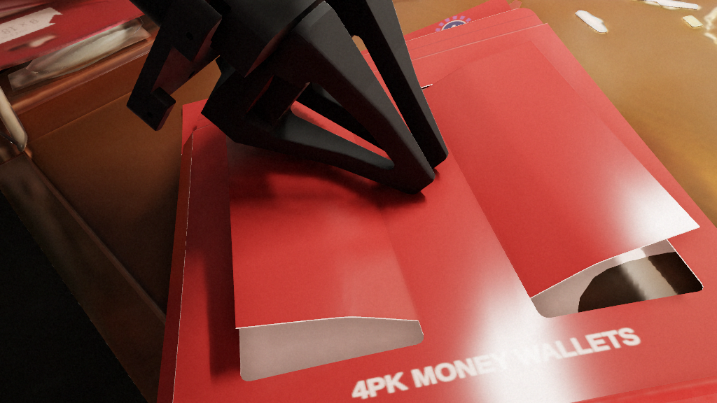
point 321,31 z distance from camera: 19.7 cm.
lens-to-point 710,233 distance: 21.7 cm.
measured distance point 305,66 to point 321,31: 1.2 cm.
point 360,182 range from camera: 24.9 cm.
depth reading for point 188,316: 20.8 cm.
camera range to point 305,66: 20.1 cm.
dist point 174,390 to point 386,47: 13.6 cm.
